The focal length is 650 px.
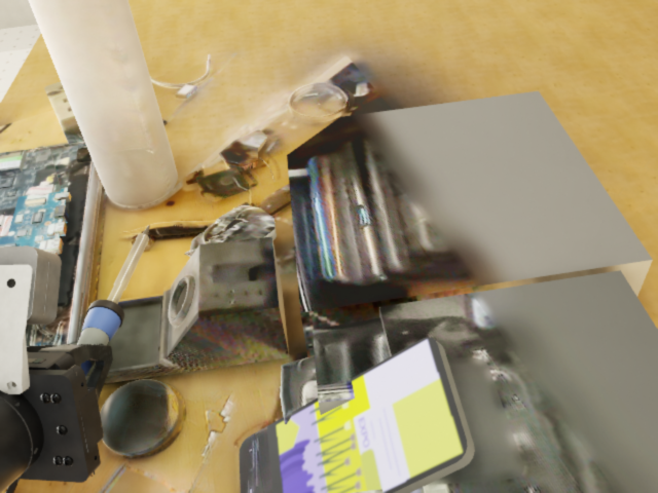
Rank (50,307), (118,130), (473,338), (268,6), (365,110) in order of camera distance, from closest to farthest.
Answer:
(50,307), (473,338), (118,130), (365,110), (268,6)

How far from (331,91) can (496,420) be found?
18.84 inches

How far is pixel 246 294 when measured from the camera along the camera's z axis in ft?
1.50

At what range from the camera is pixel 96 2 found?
1.623 ft

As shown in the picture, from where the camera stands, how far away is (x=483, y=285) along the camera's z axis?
0.45m

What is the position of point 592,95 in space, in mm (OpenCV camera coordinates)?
(290, -167, 711)

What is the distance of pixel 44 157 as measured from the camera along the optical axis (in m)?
0.68

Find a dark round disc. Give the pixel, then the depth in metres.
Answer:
[147, 402], 0.456 metres

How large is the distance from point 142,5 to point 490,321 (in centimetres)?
76.8

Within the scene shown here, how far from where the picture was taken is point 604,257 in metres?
0.46

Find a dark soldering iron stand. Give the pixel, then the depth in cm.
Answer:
(213, 297), 45.8 cm

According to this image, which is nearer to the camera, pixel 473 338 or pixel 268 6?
pixel 473 338

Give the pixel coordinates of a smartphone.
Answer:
(398, 397)

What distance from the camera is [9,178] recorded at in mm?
655

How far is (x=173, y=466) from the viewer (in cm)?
43.9

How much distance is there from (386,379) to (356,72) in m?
0.49

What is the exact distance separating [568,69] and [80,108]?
536 mm

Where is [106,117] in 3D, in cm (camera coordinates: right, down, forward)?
(-19.2, -11.1, 55.8)

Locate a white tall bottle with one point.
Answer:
[94, 93]

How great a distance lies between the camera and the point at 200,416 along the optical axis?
46.4 cm

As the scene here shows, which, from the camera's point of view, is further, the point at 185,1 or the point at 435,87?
the point at 185,1
